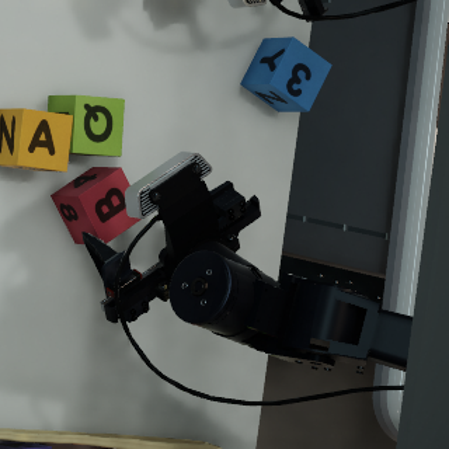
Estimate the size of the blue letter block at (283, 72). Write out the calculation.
True size ≈ 6.8 cm
Edge pixels: (254, 57), (318, 91)
Apparent size = √((318 − 254)² + (91 − 57)²) = 72 px
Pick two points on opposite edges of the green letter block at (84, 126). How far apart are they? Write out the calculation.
True size ≈ 5.2 cm
Edge pixels: (83, 155), (86, 95)
Apparent size = √((86 − 83)² + (155 − 95)²) = 60 px
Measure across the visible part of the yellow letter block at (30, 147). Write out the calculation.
True size ≈ 5.2 cm
Edge pixels: (28, 169), (35, 109)
Apparent size = √((35 − 28)² + (169 − 109)²) = 60 px
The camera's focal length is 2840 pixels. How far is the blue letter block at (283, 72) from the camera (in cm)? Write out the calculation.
Depth = focal length × true size ÷ apparent size = 2840 × 6.8 ÷ 72 = 268.2 cm
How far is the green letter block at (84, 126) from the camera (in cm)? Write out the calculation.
Depth = focal length × true size ÷ apparent size = 2840 × 5.2 ÷ 60 = 246.1 cm
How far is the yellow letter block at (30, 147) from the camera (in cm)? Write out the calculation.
Depth = focal length × true size ÷ apparent size = 2840 × 5.2 ÷ 60 = 246.1 cm
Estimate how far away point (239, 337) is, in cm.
231.1
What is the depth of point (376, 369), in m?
2.707
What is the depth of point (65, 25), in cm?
249.5
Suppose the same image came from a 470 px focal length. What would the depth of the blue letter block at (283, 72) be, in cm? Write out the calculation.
Depth = focal length × true size ÷ apparent size = 470 × 6.8 ÷ 72 = 44.4 cm
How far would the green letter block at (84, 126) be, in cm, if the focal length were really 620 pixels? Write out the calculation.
Depth = focal length × true size ÷ apparent size = 620 × 5.2 ÷ 60 = 53.7 cm
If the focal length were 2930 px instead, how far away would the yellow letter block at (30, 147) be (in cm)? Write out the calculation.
Depth = focal length × true size ÷ apparent size = 2930 × 5.2 ÷ 60 = 253.9 cm
